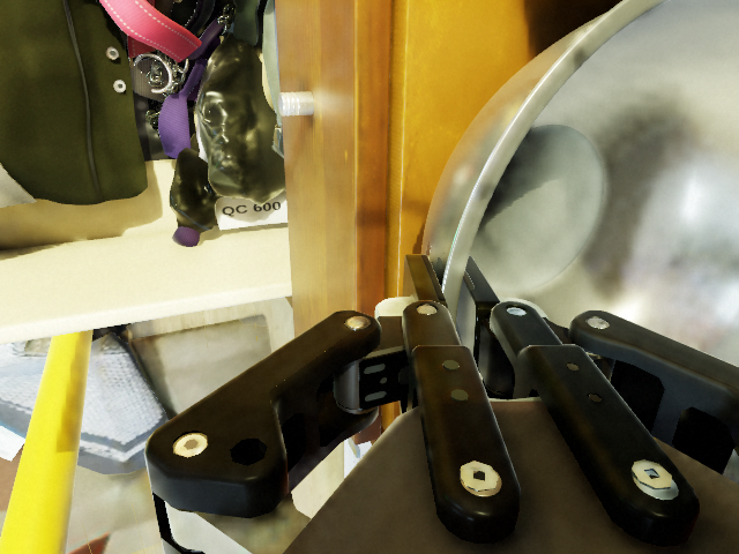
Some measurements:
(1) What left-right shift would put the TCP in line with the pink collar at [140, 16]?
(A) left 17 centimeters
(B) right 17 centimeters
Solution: A
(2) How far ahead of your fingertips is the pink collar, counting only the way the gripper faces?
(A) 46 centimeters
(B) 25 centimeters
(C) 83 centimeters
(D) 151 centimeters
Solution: B
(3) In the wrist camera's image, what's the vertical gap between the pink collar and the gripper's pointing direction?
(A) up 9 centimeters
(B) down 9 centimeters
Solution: A
